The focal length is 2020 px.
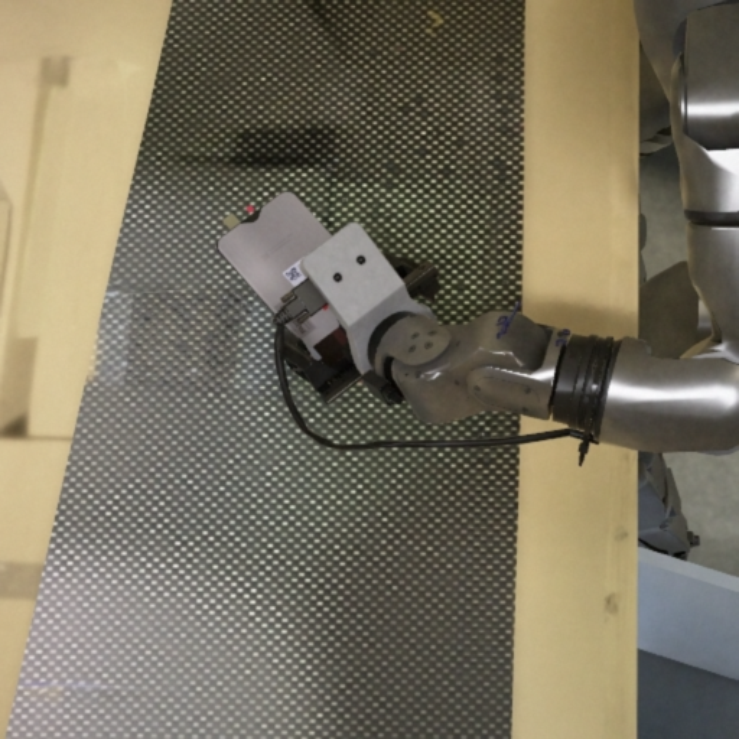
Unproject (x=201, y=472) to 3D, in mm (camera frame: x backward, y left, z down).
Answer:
(-1432, 119, 73)

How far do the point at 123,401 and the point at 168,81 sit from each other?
26.3 centimetres

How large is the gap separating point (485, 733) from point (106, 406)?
0.36 metres

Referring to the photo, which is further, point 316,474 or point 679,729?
point 679,729

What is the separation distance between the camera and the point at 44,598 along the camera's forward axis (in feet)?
4.60

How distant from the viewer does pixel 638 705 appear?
2139mm

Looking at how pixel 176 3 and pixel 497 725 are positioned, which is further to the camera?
pixel 176 3

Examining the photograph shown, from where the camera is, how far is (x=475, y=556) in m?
1.40

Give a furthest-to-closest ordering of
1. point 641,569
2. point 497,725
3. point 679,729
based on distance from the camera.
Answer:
point 679,729 → point 641,569 → point 497,725

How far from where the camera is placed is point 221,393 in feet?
4.77

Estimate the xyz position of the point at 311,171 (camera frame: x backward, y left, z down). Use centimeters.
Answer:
(-151.7, 4.4, -14.9)

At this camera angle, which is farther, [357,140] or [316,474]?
[357,140]

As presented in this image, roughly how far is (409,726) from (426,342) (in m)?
0.26

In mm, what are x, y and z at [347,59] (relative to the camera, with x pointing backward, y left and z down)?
(-1552, 17, -237)

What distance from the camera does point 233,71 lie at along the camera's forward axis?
1.55m

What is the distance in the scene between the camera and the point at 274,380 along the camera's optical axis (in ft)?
4.78

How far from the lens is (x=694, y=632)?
6.686 feet

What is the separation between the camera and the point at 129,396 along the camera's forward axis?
4.773ft

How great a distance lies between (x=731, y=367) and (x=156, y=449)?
1.389ft

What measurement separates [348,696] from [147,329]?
0.31 meters

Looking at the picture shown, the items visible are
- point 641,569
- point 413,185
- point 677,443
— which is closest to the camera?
point 677,443

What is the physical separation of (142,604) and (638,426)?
0.37 m

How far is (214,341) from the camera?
57.82 inches
